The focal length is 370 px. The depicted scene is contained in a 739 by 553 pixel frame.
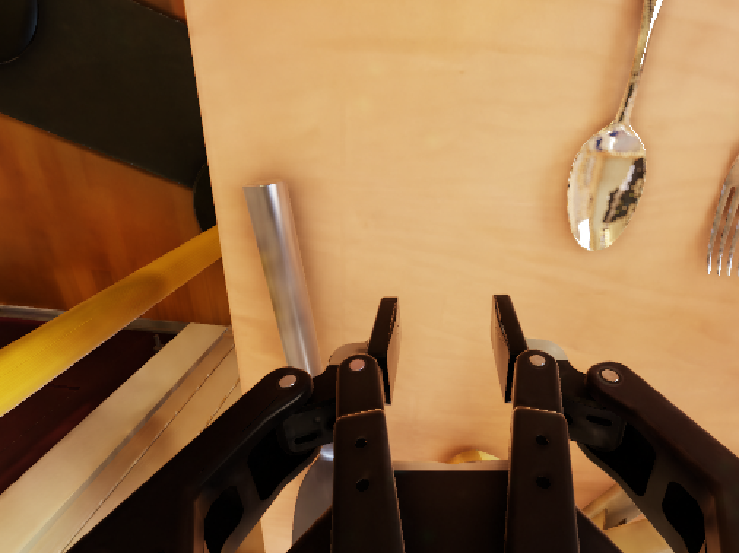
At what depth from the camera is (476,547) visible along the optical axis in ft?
0.220

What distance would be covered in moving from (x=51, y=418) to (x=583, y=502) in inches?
45.68

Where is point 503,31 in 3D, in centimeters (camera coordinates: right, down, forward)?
(6.5, -11.8, 15.7)

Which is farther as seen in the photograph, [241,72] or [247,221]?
[247,221]

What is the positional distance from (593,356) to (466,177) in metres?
0.154

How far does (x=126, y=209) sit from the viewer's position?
115.4cm

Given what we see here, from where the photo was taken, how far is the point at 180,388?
1.096m

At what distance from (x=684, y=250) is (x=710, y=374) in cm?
10.3

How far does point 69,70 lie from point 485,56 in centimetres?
117.6

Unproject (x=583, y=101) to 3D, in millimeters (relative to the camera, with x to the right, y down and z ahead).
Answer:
(110, -90, 162)

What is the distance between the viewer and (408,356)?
26.3 cm

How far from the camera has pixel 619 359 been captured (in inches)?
9.03

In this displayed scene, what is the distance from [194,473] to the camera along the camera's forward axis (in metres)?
0.089

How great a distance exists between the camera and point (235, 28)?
0.186m

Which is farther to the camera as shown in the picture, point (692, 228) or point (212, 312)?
point (212, 312)

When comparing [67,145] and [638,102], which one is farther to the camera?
[67,145]

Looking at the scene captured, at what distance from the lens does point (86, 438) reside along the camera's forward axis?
0.956m
